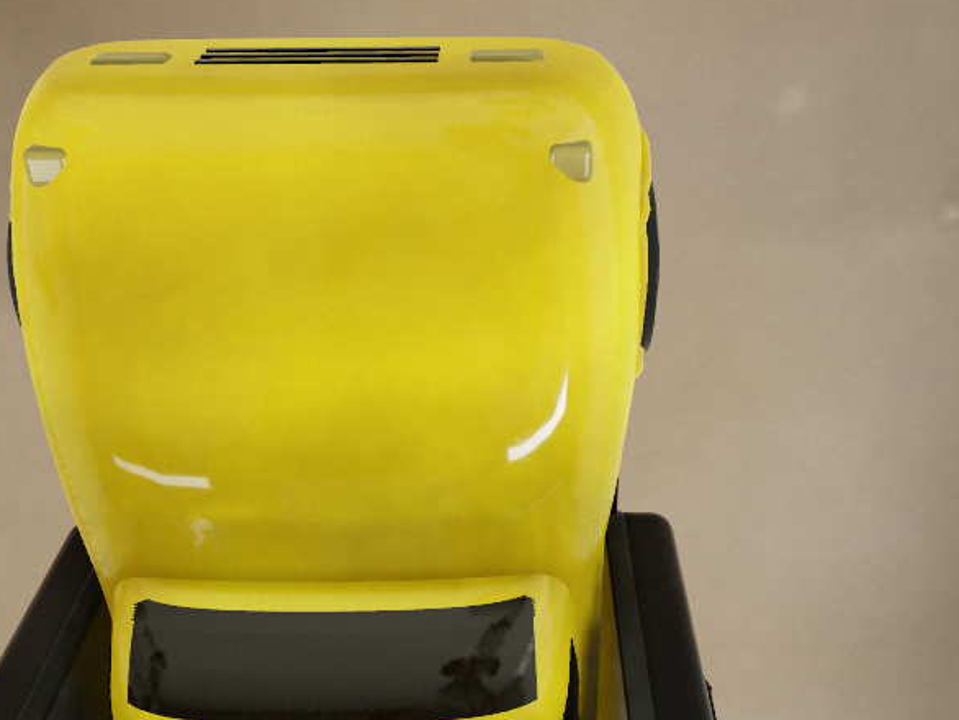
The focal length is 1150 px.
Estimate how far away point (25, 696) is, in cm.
8.3
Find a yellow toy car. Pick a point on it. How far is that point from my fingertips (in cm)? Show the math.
Where the fingertips would meet: pixel (380, 581), depth ~ 11.2 cm
Yellow toy car: pixel (362, 254), depth ~ 7.2 cm
Forward = object depth - fingertip depth = 7.2 - 11.2 = -4.0 cm
Right of the fingertips ~ 0.3 cm
Down from the fingertips ~ -2.5 cm
Total distance = sqrt(forward**2 + right**2 + down**2) = sqrt((-4.0)**2 + 0.3**2 + (-2.5)**2) = 4.7 cm
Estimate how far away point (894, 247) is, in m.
0.23
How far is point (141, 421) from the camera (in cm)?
7.7
